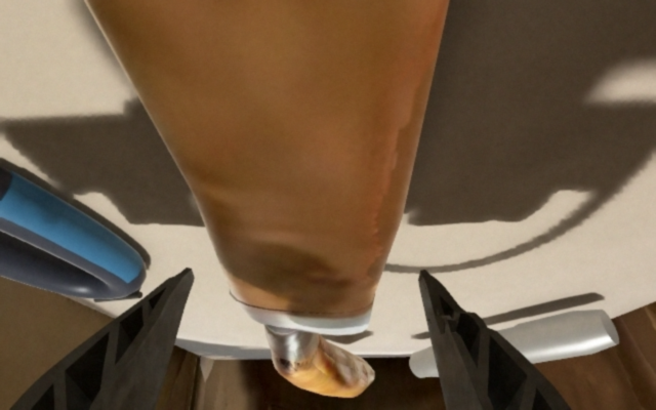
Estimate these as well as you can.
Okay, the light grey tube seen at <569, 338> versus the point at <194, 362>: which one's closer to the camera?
The light grey tube seen at <569, 338>.
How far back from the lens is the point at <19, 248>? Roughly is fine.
12 cm.
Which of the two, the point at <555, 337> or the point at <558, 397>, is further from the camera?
The point at <555, 337>.
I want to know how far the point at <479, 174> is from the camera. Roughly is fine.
10 cm.
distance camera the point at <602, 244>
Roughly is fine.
13 cm.
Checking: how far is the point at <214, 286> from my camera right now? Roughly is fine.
17 cm.
